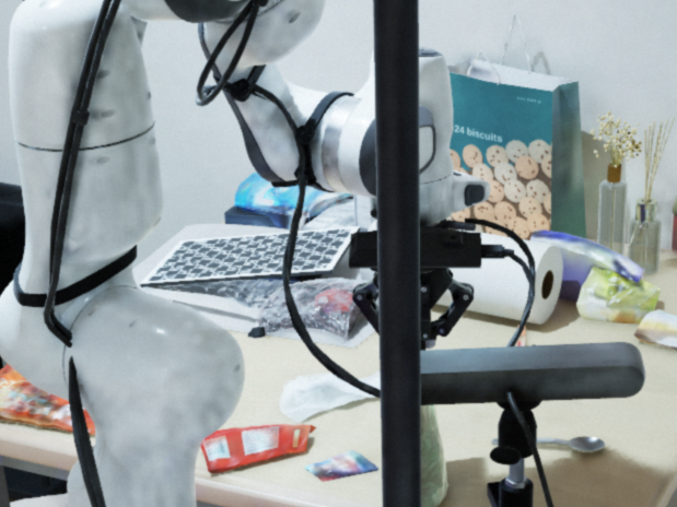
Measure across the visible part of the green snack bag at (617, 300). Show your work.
Real size ≈ 6.4 cm
Edges: (611, 322), (624, 277)
Apparent size = √((624 - 611)² + (322 - 277)²) = 47 px
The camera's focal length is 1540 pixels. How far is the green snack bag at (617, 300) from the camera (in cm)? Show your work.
Distance from the camera = focal length × real size / apparent size = 1540 × 6.4 / 47 = 209.7 cm
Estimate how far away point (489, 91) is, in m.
2.282
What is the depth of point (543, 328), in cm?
213.8
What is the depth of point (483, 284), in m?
2.123
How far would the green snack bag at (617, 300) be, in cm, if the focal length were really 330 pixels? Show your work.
Distance from the camera = focal length × real size / apparent size = 330 × 6.4 / 47 = 44.9 cm
